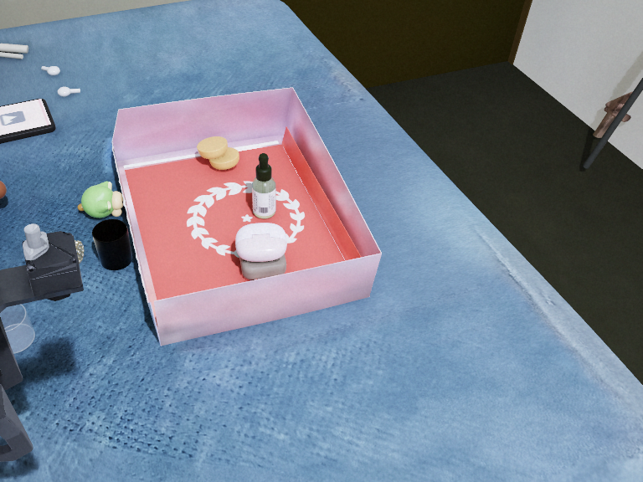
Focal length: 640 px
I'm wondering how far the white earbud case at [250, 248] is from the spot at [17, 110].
About 441 mm
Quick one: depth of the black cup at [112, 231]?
About 694 mm
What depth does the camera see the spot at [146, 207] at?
About 760 mm
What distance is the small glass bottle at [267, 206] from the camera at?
About 739 mm
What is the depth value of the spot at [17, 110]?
About 875 mm
